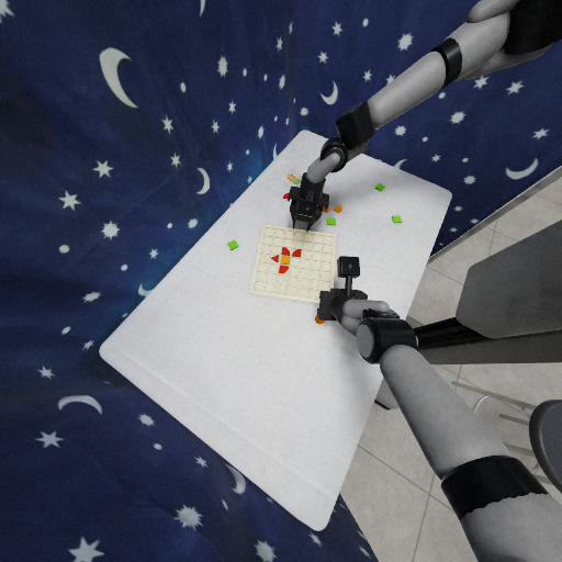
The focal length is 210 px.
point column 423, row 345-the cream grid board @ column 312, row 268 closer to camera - the cream grid board @ column 312, row 268
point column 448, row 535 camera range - 37 in
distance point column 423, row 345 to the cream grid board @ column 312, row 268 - 20 in
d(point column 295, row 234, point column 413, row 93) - 15 in
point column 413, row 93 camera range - 14 in
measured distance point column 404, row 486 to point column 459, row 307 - 43 in
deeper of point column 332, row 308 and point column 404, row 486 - point column 404, row 486
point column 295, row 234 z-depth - 25 in
